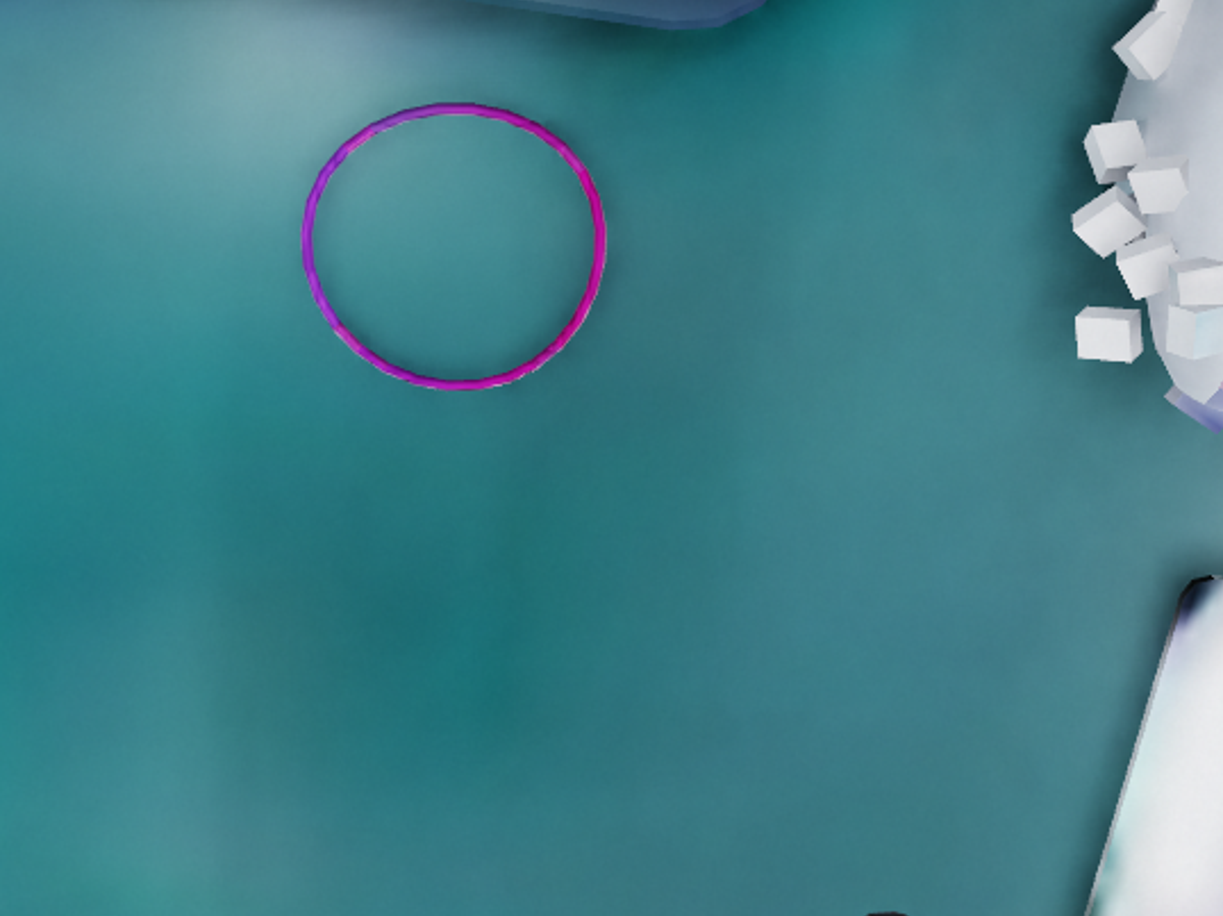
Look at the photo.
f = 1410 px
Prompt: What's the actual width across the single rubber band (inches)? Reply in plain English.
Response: 1.3 inches wide.

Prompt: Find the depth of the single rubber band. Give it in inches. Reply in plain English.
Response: 6.1 inches.

